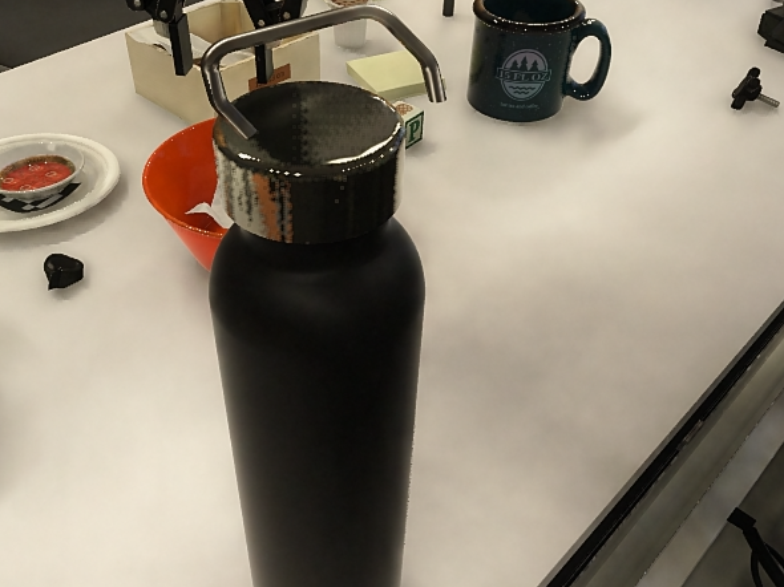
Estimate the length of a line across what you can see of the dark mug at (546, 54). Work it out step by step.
Physical size ≈ 13.1 cm
Endpoints: (471, 50), (611, 59)
Apparent size = √((611 - 471)² + (59 - 50)²) = 140 px
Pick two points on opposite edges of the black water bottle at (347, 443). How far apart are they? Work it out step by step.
Physical size ≈ 6.8 cm
Endpoints: (231, 447), (413, 441)
Apparent size = √((413 - 231)² + (447 - 441)²) = 182 px
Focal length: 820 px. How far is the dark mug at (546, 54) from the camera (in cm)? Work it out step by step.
Distance from the camera = focal length × physical size / apparent size = 820 × 13.1 / 140 = 76.7 cm
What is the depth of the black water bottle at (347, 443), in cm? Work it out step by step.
Distance from the camera = focal length × physical size / apparent size = 820 × 6.8 / 182 = 30.6 cm
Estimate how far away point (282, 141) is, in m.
0.22
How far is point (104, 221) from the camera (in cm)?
66.4
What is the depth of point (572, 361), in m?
0.55
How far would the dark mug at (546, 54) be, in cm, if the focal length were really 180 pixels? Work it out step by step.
Distance from the camera = focal length × physical size / apparent size = 180 × 13.1 / 140 = 16.8 cm
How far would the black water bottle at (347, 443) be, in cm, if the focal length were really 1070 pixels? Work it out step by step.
Distance from the camera = focal length × physical size / apparent size = 1070 × 6.8 / 182 = 40.0 cm
